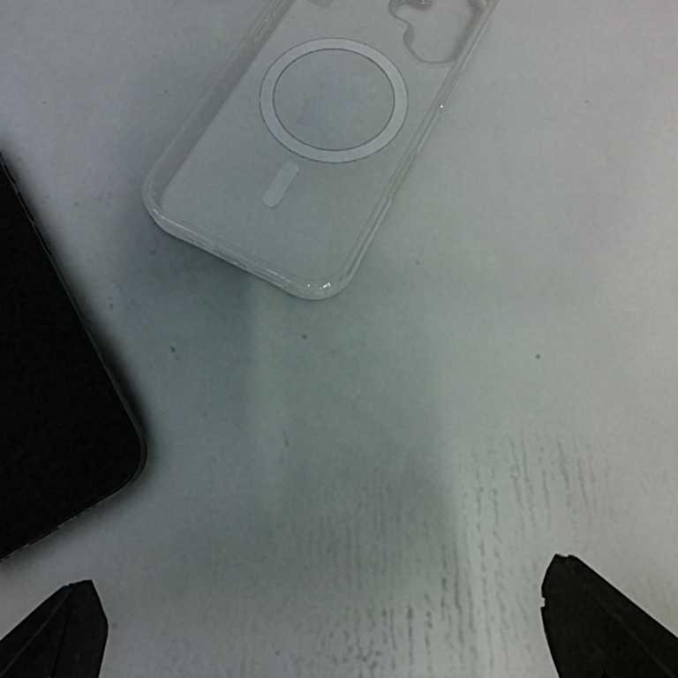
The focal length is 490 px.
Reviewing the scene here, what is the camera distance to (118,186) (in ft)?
0.568

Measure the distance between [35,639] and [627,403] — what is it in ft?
0.554

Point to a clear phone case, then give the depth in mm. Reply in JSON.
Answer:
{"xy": [282, 140], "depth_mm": 178}

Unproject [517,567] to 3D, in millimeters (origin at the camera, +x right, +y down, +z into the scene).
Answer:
(54, 69, 149)

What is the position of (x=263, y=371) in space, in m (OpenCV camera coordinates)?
(-0.025, 0.010, 0.160)

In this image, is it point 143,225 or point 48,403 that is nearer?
point 48,403

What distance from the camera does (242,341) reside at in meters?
0.162

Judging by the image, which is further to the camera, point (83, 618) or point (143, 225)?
point (143, 225)

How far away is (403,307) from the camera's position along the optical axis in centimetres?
16.8

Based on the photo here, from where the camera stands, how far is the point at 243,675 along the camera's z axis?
139 millimetres

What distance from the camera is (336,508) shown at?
151mm

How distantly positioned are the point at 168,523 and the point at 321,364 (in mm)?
67

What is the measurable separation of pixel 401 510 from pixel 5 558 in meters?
0.114

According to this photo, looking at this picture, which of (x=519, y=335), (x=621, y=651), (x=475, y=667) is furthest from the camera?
(x=519, y=335)

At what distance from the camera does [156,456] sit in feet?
0.498

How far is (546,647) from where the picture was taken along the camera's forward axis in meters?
0.144

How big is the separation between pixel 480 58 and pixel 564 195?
65mm

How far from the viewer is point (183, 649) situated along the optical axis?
139 mm
